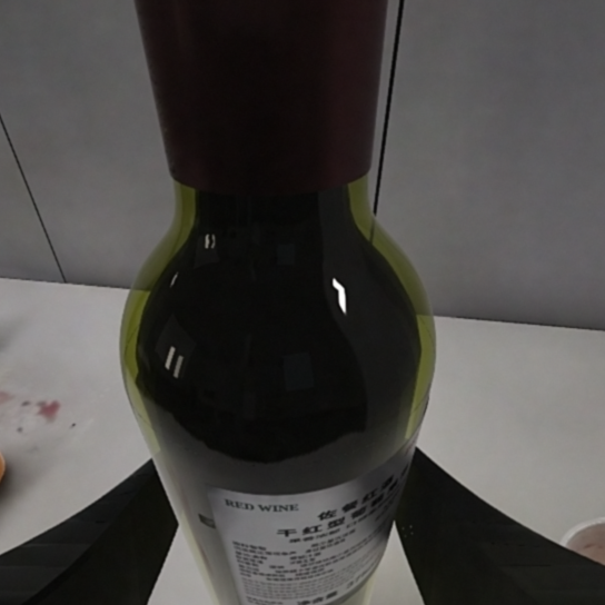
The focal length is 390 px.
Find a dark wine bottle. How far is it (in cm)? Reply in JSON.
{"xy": [273, 344], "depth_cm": 5.1}
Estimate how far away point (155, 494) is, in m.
0.097
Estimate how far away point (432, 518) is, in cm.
9.0
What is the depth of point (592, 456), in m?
0.299
